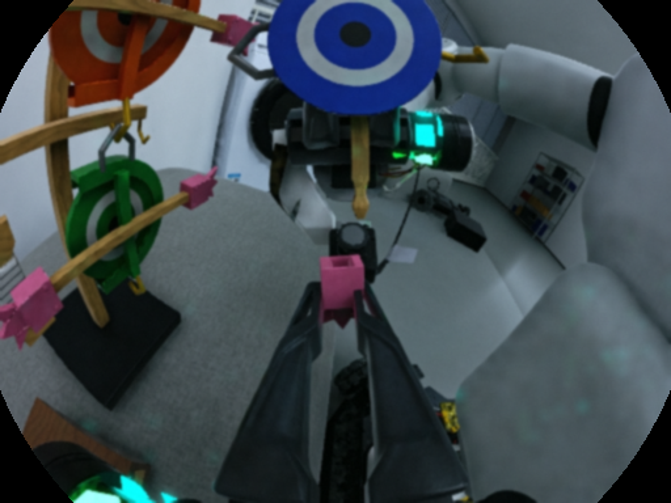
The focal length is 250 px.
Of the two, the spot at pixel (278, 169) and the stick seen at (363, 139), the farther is the spot at pixel (278, 169).
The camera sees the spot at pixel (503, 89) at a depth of 17 centimetres.
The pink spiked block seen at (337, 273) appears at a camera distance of 8 centimetres.
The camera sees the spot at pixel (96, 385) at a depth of 12 centimetres.
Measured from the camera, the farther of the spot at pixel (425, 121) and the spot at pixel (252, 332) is the spot at pixel (252, 332).
